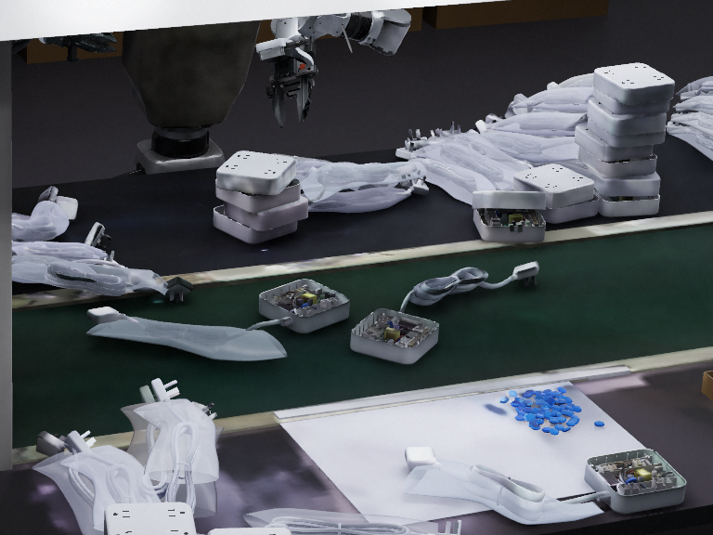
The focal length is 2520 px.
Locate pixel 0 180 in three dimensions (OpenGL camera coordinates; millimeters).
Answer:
(-418, 102, -2955)

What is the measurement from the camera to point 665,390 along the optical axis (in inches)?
134.68

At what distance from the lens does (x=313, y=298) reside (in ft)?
11.738

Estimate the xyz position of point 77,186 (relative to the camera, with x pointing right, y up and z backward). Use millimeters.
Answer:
(-440, 128, -3965)

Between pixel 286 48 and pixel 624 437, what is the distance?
918 mm

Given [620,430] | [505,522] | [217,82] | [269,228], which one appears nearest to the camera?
[505,522]

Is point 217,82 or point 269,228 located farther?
point 217,82

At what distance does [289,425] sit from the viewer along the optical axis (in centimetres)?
325.6

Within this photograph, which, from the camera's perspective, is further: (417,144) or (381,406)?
(417,144)

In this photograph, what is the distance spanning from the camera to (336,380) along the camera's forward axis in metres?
3.398

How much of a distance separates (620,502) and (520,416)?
0.864 ft

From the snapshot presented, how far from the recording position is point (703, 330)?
3614 millimetres

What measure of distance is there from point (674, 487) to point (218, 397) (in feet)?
2.023

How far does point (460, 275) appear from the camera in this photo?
12.107ft

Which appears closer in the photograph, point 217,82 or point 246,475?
point 246,475

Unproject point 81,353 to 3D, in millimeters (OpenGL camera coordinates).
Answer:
(-375, -117, -3427)

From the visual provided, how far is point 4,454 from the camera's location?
10.165ft

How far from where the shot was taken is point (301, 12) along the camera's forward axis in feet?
9.328

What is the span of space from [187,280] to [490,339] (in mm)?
453

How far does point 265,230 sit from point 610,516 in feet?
2.989

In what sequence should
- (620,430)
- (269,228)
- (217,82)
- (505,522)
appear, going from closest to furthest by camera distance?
(505,522) < (620,430) < (269,228) < (217,82)

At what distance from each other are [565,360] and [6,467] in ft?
2.718

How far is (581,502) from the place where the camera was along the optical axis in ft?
10.134
